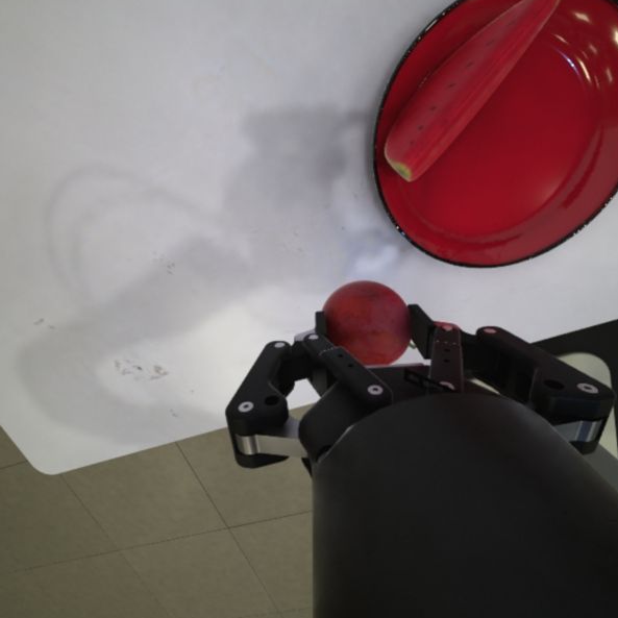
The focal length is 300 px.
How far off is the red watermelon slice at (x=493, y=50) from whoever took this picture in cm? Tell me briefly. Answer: 22.6 cm.
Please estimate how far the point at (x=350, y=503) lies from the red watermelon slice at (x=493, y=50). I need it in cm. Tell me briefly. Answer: Estimated: 31.4 cm.
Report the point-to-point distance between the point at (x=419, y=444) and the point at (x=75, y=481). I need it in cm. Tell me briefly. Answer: Somewhere around 176.6 cm.
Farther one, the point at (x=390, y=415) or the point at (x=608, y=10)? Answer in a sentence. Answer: The point at (x=608, y=10) is farther.
